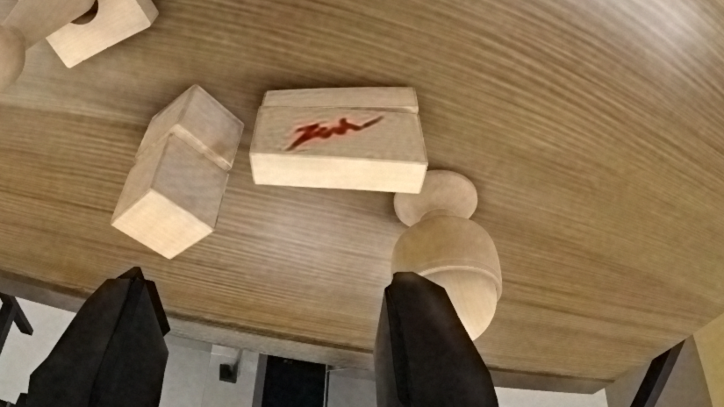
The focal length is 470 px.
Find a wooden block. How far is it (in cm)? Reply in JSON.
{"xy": [339, 151], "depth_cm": 15.6}
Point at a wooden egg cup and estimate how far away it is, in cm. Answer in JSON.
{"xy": [448, 224], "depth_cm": 18.7}
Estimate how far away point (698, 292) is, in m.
0.28
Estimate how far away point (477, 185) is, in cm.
21.7
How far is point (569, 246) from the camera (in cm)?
24.7
